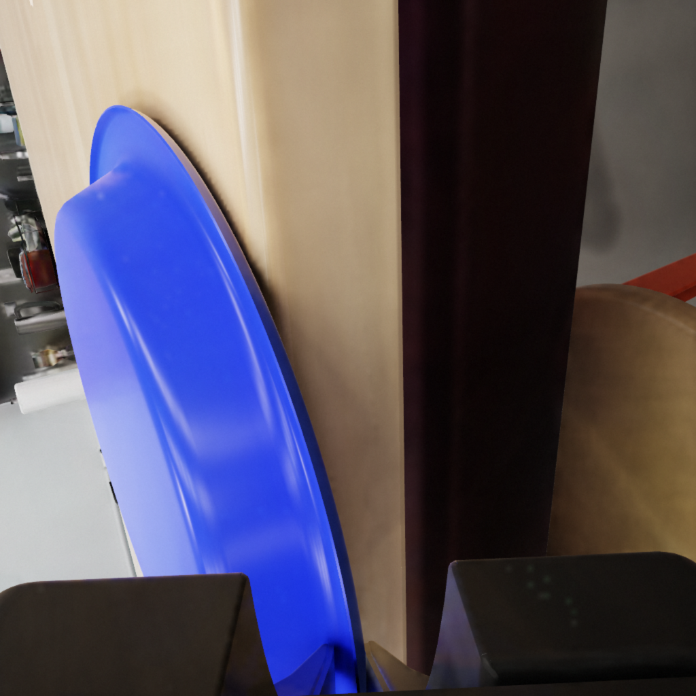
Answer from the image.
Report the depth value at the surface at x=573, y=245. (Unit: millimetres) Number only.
207
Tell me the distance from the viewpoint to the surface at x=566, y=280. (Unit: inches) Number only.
8.3
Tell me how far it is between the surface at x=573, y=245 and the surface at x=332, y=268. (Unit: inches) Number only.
3.9
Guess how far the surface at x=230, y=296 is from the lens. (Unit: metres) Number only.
0.145
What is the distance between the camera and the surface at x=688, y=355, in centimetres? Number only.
40.3
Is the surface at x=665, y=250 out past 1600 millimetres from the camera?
no
